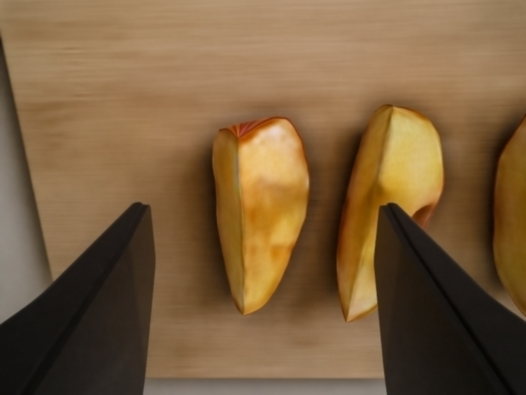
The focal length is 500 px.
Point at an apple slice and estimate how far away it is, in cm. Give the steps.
Pixel: (271, 211)
Edges: (217, 219), (306, 212)
Apparent size = √((306 − 217)² + (219 − 212)²) = 89 px
Actual size ≈ 2.6 cm
Depth = focal length × actual size ÷ apparent size = 500 × 2.6 ÷ 89 = 14.6 cm
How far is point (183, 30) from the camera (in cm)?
13.2
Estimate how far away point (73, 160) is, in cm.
14.7
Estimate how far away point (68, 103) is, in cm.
14.0
